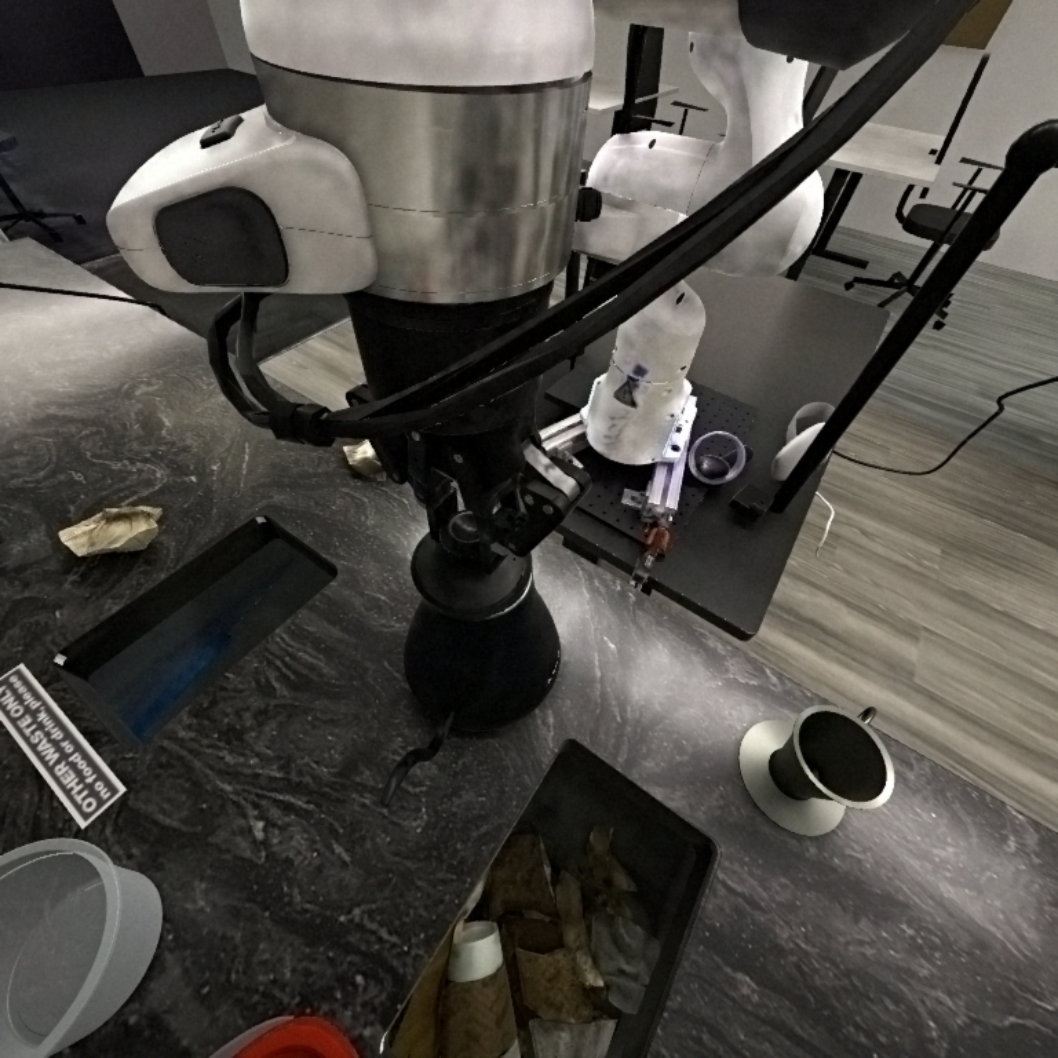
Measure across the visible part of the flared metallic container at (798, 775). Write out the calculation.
Actual size ≈ 11.3 cm
Endpoints: (746, 792), (886, 749)
Size in pixels = √((886 - 746)² + (792 - 749)²) = 146 px
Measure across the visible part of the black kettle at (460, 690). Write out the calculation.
Actual size ≈ 11.8 cm
Endpoints: (413, 618), (486, 731)
Size in pixels = √((486 - 413)² + (731 - 618)²) = 135 px
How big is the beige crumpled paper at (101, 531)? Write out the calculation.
Actual size ≈ 10.3 cm
Endpoints: (59, 536), (156, 525)
Size in pixels = √((156 - 59)² + (536 - 525)²) = 98 px
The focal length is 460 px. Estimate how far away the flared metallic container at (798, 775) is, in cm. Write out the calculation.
Depth = focal length · actual size / size in pixels = 460 · 11.3 / 146 = 35.6 cm
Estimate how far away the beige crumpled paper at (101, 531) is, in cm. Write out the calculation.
Depth = focal length · actual size / size in pixels = 460 · 10.3 / 98 = 48.3 cm
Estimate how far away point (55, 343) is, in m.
0.750
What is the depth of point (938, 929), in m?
0.349
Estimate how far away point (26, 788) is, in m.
0.371
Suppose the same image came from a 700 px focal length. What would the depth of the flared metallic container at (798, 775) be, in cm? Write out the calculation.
Depth = focal length · actual size / size in pixels = 700 · 11.3 / 146 = 54.2 cm
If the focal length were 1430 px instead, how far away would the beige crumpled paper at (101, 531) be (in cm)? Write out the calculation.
Depth = focal length · actual size / size in pixels = 1430 · 10.3 / 98 = 150.3 cm
